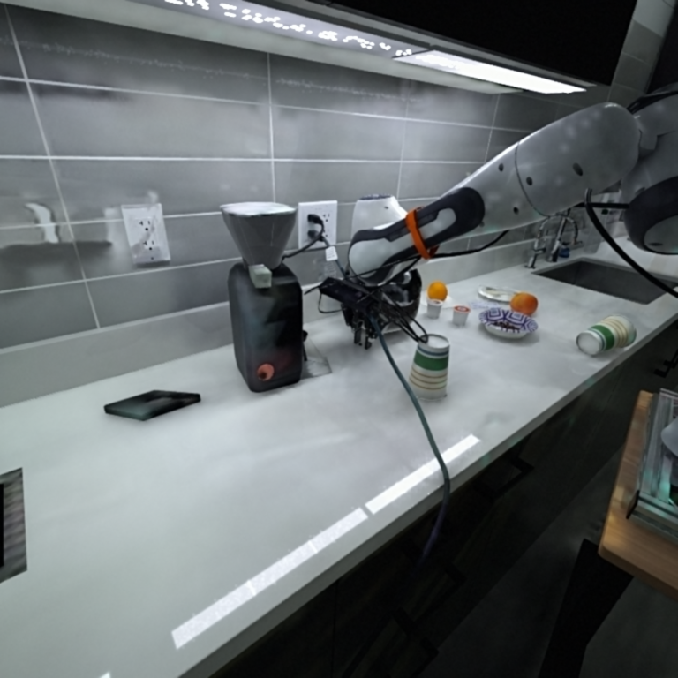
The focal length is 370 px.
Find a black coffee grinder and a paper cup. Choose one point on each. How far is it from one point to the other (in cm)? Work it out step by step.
Black coffee grinder: at (264, 368), depth: about 70.6 cm
Paper cup: at (613, 336), depth: about 90.5 cm
Gap across the image: about 81.4 cm
Depth gap = 90.5 - 70.6 = 19.9 cm
Straight-line distance = sqrt(gap across the image^2 + depth gap^2) = sqrt(81.4^2 + 19.9^2) = 83.8 cm
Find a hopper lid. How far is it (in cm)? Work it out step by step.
Location: (249, 208)
Edge pixels: (220, 209), (297, 209)
Span in pixels = 297 - 220 = 77 px
Real span: about 13.3 cm
Depth = focal length * real span / span in pixels = 370 * 13.3 / 77 = 63.9 cm
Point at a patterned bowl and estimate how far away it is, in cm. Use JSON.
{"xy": [525, 326], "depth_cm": 103.0}
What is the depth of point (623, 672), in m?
1.065
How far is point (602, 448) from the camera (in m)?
1.431
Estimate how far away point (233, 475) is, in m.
0.557
